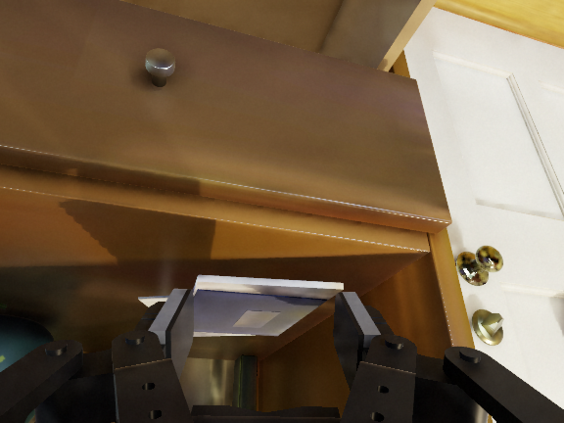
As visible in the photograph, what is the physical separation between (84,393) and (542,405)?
4.16 inches

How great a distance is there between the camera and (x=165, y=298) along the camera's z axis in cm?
16.6

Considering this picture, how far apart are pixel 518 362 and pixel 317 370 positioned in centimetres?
53.1

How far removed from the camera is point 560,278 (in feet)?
2.81

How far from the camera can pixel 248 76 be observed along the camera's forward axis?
24.3cm

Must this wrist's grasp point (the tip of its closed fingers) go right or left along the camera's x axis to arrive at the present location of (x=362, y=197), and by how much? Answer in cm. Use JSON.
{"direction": "right", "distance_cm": 5.1}

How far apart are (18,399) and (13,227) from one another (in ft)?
0.53

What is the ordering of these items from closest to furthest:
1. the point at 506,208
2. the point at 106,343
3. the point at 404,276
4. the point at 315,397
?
the point at 404,276
the point at 315,397
the point at 106,343
the point at 506,208

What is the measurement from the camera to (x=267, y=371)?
20.08 inches

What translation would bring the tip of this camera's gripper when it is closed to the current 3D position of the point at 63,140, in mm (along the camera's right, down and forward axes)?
(-94, -73, 31)

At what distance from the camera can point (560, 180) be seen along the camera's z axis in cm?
102.8

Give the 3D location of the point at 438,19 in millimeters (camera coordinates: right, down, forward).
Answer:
(475, -586, 1243)

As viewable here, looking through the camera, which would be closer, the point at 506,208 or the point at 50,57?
the point at 50,57

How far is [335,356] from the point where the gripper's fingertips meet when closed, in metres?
0.21

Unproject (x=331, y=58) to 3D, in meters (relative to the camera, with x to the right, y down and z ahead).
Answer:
(0.034, -0.105, 0.278)

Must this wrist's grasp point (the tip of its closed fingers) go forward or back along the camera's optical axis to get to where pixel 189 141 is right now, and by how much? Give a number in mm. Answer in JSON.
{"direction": "forward", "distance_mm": 53}

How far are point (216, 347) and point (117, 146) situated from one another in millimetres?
338

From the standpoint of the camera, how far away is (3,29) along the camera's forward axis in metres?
0.20

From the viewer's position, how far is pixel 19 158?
0.589 feet

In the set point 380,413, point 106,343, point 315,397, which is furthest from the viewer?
point 106,343

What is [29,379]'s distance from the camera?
0.09 metres

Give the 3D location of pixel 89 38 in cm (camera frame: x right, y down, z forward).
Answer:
(-10.6, -9.5, 21.8)

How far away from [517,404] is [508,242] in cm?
88.3

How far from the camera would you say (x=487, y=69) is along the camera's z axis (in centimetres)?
120.0

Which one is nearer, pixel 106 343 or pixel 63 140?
pixel 63 140

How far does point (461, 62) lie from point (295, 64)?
1.10 m

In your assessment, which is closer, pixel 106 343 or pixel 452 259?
pixel 452 259
